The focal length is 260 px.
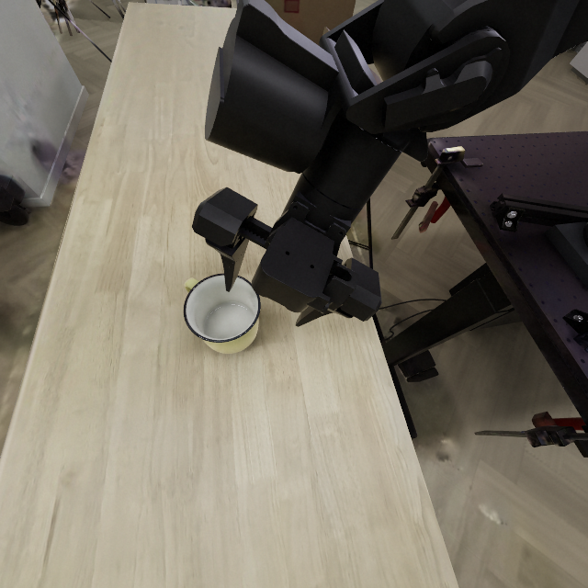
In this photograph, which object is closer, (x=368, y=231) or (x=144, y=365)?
(x=144, y=365)

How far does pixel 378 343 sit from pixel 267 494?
25.8 centimetres

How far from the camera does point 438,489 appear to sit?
92.3cm

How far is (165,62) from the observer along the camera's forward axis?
2.440ft

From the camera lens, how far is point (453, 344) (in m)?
1.184

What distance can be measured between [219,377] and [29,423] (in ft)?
0.769

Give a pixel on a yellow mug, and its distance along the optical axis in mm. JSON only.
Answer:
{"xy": [214, 321], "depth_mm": 397}

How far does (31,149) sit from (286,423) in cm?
178.0

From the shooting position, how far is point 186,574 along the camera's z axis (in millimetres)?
277

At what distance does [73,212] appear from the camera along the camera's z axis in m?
0.476

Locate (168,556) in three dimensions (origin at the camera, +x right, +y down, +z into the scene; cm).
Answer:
(-13.8, 28.8, 28.2)

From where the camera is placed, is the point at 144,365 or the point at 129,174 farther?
the point at 129,174

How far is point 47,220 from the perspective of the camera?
4.192ft

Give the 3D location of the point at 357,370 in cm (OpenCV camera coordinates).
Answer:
(9.8, 11.7, 39.3)

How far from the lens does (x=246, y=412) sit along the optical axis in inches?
13.91

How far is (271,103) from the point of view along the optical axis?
0.132 metres

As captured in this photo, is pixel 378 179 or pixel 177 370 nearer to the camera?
pixel 378 179

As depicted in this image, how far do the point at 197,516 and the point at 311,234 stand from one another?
345 millimetres
